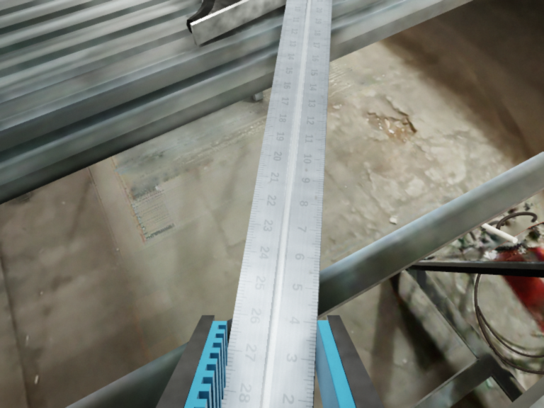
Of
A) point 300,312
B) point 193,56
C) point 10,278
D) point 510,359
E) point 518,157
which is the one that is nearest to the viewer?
point 300,312

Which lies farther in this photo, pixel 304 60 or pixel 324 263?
pixel 324 263

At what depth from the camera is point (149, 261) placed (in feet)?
3.370

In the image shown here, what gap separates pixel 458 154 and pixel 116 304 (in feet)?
4.259

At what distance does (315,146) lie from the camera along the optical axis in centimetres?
12.8

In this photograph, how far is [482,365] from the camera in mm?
779

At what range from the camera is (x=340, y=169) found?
120.0 cm

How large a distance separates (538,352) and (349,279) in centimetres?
112.6

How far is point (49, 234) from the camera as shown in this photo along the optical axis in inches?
42.27

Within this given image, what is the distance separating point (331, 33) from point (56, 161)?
0.497 ft

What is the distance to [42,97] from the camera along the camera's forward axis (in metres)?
0.156

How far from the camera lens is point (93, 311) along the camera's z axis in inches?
37.53

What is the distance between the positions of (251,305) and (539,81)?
186.9 cm

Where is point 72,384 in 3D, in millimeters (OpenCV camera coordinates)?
(-529, 480, 861)

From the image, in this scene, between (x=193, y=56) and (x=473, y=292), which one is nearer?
(x=193, y=56)

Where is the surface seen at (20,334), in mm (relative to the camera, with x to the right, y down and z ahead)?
(-714, 372, 922)

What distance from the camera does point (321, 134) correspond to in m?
0.131

